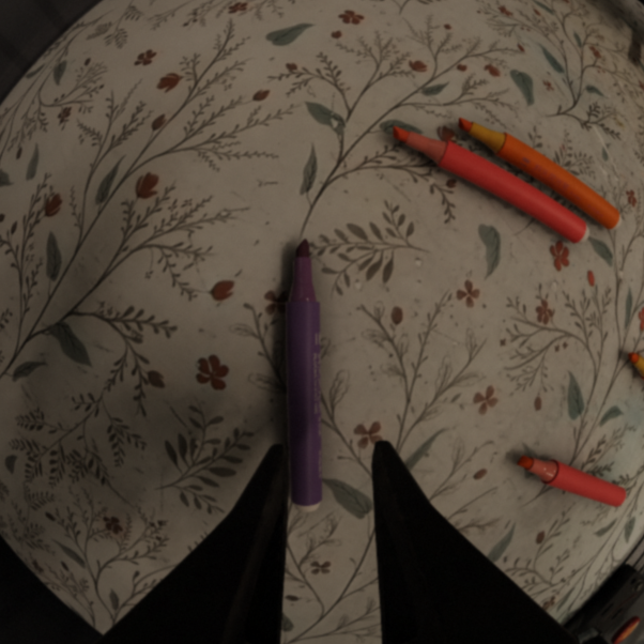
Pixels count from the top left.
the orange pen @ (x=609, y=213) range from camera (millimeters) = 136
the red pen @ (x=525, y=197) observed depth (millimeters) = 136
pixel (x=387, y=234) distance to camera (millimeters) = 150
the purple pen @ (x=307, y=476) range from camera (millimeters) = 134
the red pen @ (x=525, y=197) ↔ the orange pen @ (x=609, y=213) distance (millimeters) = 69
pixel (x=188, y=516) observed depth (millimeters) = 148
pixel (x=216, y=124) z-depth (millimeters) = 149
